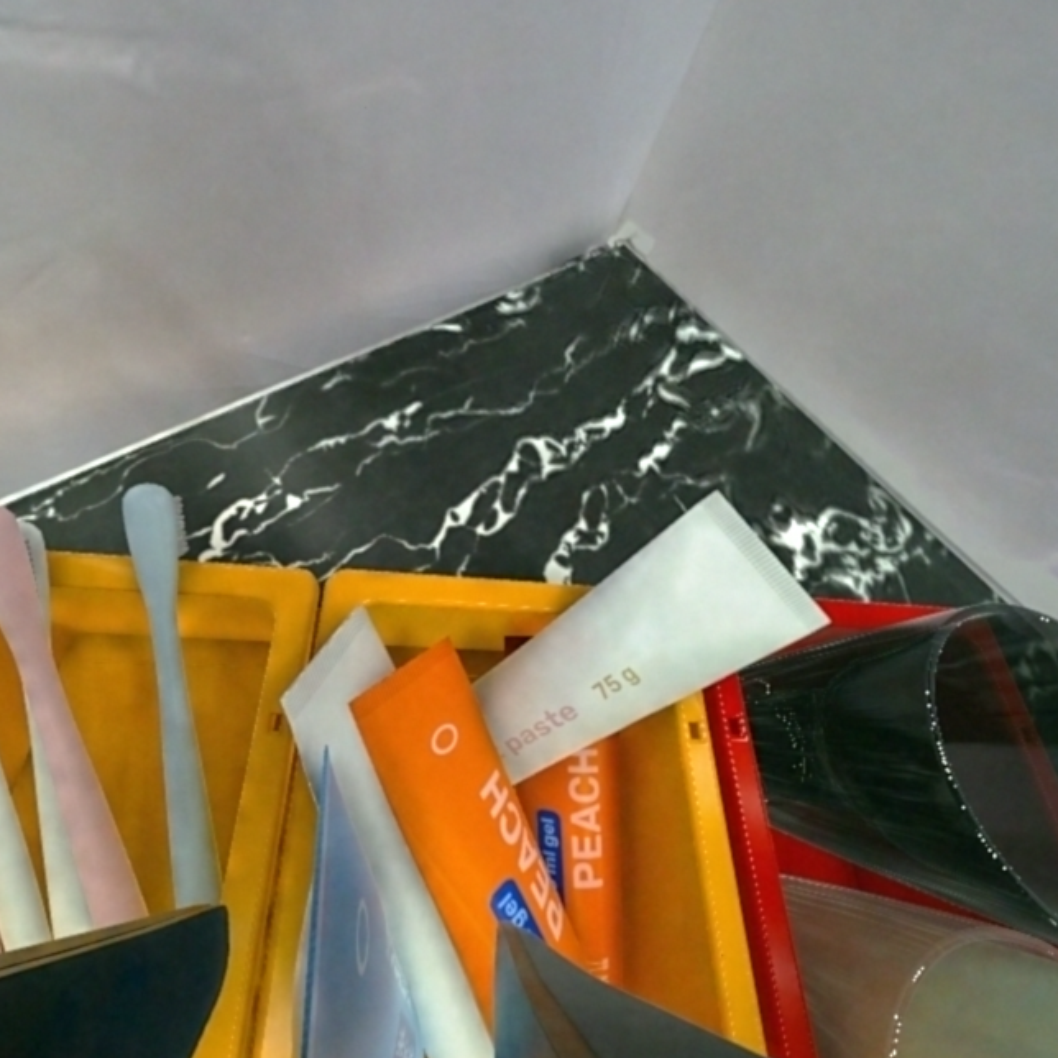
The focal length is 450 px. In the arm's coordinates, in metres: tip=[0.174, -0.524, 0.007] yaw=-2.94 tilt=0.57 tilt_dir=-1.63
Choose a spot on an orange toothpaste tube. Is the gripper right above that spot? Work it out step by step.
Orange toothpaste tube: at (416, 720)
Going straight down, the gripper lands at: (371, 835)
Error right in the image: about 0.010 m
Error up in the image: about 0.024 m
Image right, in the arm's axes = (cos(yaw), sin(yaw)) = (cos(-2.94), sin(-2.94)) = (-0.980, -0.200)
Image up, in the arm's axes = (-sin(yaw), cos(yaw)) = (0.200, -0.980)
Move = error right * image right + error up * image up = 0.010 * (-0.980, -0.200) + 0.024 * (0.200, -0.980) = (-0.005, -0.026) m
New position = tip + move = (0.174, -0.524) + (-0.005, -0.026) = (0.169, -0.550) m
Distance to move = sqrt((-0.005)^2 + (-0.026)^2) = 0.026 m
Lined up (within 0.02 m)? 0.026 >= 0.02, so no
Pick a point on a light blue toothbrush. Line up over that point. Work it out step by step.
Light blue toothbrush: at (191, 868)
Going straight down, the gripper lands at: (371, 835)
Error right in the image: about -0.052 m
Error up in the image: about -0.016 m
Image right, in the arm's axes = (cos(yaw), sin(yaw)) = (cos(-2.94), sin(-2.94)) = (-0.980, -0.200)
Image up, in the arm's axes = (-sin(yaw), cos(yaw)) = (0.200, -0.980)
Move = error right * image right + error up * image up = -0.052 * (-0.980, -0.200) + (-0.016) * (0.200, -0.980) = (0.048, 0.026) m
New position = tip + move = (0.174, -0.524) + (0.048, 0.026) = (0.222, -0.498) m
Distance to move = sqrt(0.048^2 + 0.026^2) = 0.055 m
Already lined up (within 0.02 m)? 0.055 >= 0.02, so no
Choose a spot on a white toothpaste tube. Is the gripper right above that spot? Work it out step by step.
White toothpaste tube: at (636, 625)
Going straight down, the gripper lands at: (371, 835)
Error right in the image: about 0.068 m
Error up in the image: about 0.047 m
Image right, in the arm's axes = (cos(yaw), sin(yaw)) = (cos(-2.94), sin(-2.94)) = (-0.980, -0.200)
Image up, in the arm's axes = (-sin(yaw), cos(yaw)) = (0.200, -0.980)
Move = error right * image right + error up * image up = 0.068 * (-0.980, -0.200) + 0.047 * (0.200, -0.980) = (-0.057, -0.060) m
New position = tip + move = (0.174, -0.524) + (-0.057, -0.060) = (0.117, -0.584) m
Distance to move = sqrt((-0.057)^2 + (-0.060)^2) = 0.083 m
Lined up (within 0.02 m)? 0.083 >= 0.02, so no
